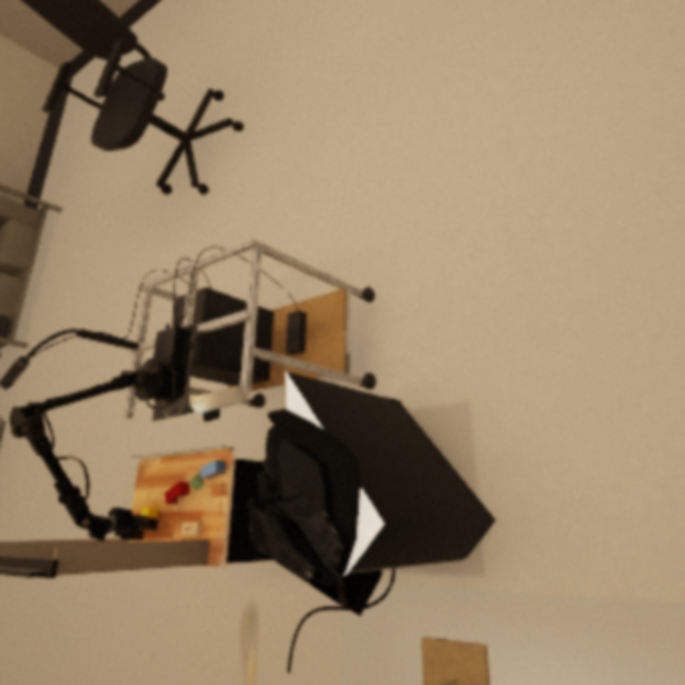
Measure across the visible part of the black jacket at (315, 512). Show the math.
True size ≈ 26.3 cm
Endpoints: (280, 565), (354, 455)
Size in the image = √((354 - 280)² + (565 - 455)²) = 133 px
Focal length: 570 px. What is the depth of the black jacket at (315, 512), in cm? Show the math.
Distance from the camera = focal length × true size / size in the image = 570 × 26.3 / 133 = 112.7 cm
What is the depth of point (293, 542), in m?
1.158
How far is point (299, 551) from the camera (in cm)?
114.8
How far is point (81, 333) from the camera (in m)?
1.607
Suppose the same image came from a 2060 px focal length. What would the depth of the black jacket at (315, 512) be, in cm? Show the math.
Distance from the camera = focal length × true size / size in the image = 2060 × 26.3 / 133 = 407.4 cm
